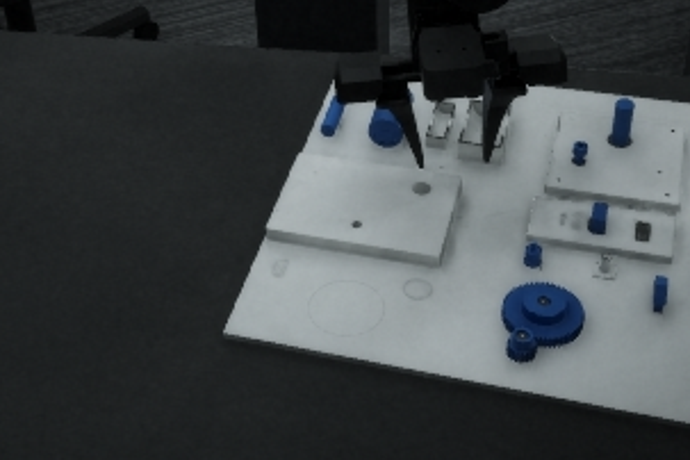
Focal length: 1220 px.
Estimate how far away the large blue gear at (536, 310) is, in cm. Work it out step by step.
Real size ≈ 6.3 cm
Edges: (505, 297), (582, 329)
Size in pixels = √((582 − 505)² + (329 − 297)²) = 83 px
Distance from the camera = focal length × real size / size in pixels = 1220 × 6.3 / 83 = 92.6 cm
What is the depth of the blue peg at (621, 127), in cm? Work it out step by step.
Real size ≈ 4.5 cm
Edges: (618, 145), (626, 98)
Size in pixels = √((626 − 618)² + (145 − 98)²) = 48 px
Distance from the camera = focal length × real size / size in pixels = 1220 × 4.5 / 48 = 114.4 cm
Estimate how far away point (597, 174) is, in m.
1.08
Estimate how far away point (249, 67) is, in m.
1.28
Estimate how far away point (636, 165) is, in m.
1.08
